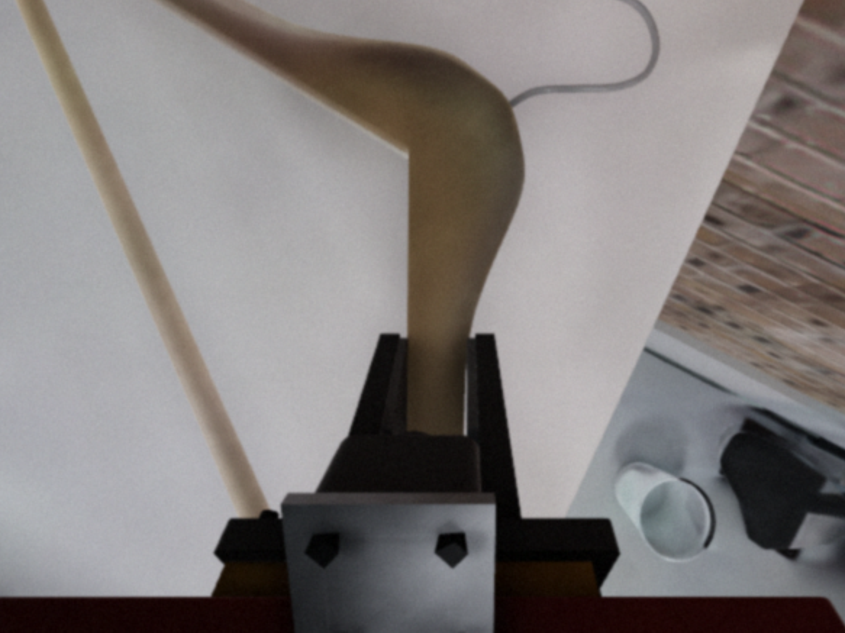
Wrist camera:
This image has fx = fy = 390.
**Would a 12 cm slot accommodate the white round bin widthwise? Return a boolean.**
False

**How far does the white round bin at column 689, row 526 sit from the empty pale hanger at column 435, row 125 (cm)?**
A straight line from the empty pale hanger at column 435, row 125 to the white round bin at column 689, row 526 would be 180.0 cm long.

